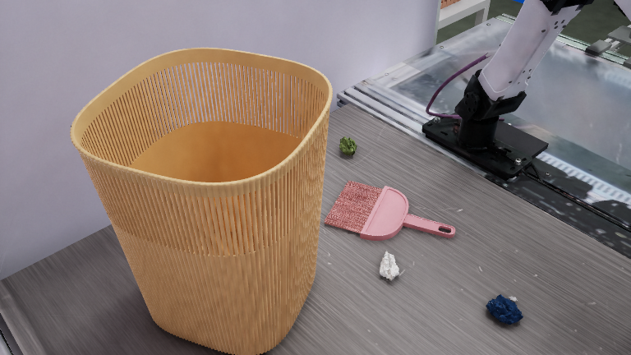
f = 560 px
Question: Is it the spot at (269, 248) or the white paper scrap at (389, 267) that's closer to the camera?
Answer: The spot at (269, 248)

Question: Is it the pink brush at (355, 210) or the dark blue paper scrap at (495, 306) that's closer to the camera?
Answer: The dark blue paper scrap

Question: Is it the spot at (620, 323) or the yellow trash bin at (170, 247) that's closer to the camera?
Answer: The yellow trash bin at (170, 247)

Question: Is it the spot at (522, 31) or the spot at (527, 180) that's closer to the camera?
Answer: The spot at (522, 31)

